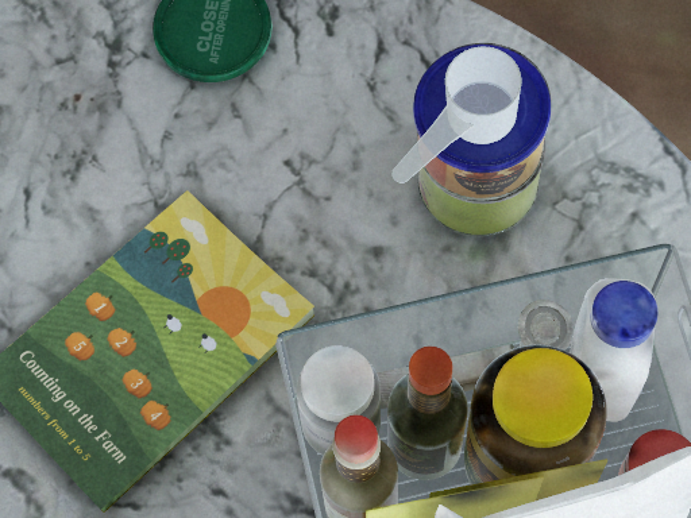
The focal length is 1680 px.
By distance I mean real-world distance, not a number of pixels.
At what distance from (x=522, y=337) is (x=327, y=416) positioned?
0.434 feet

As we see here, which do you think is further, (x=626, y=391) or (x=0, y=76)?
(x=0, y=76)

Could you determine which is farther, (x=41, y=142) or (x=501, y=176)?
(x=41, y=142)

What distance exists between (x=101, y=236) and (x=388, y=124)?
0.22 m

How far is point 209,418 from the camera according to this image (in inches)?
44.22

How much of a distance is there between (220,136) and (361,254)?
0.444 feet

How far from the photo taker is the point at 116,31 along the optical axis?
123.2cm

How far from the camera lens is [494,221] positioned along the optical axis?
1.14 metres

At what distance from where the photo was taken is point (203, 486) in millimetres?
1107

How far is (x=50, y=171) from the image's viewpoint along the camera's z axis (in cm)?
119.2

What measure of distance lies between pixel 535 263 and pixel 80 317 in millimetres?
314

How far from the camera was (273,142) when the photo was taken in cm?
119.6

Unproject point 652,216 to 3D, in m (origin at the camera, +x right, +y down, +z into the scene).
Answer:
(0.214, -0.030, 1.167)

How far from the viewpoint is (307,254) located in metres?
1.16

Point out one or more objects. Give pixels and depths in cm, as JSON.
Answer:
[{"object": "dark green bottle", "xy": [433, 425], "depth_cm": 99.5}, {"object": "measuring cup", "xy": [468, 80], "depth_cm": 106.1}]

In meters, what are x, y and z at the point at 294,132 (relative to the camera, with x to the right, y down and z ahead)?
(-0.036, -0.090, 1.198)

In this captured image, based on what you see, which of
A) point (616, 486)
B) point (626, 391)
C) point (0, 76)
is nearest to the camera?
point (616, 486)

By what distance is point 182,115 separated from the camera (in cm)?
120.6
